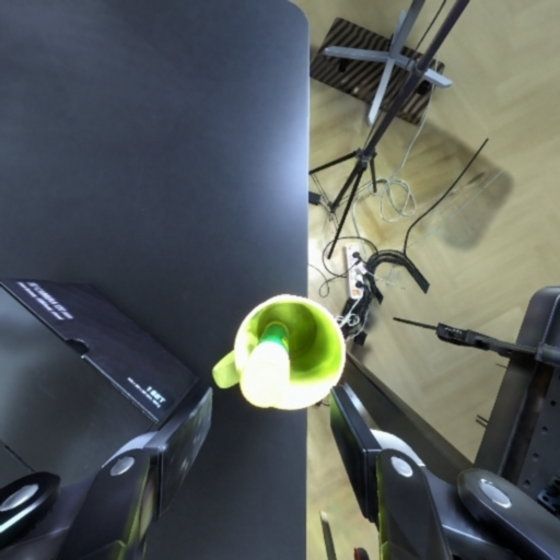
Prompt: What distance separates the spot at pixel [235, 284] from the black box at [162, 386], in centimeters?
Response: It's about 13 centimeters.

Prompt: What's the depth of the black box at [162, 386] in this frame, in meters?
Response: 0.17 meters from the camera.

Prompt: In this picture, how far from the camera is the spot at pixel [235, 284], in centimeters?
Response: Estimated at 23 centimeters.

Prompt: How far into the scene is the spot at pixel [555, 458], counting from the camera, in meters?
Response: Depth: 0.18 meters.

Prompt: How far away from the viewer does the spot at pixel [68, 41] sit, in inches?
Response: 10 inches.

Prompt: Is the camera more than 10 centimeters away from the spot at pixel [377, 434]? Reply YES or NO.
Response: NO

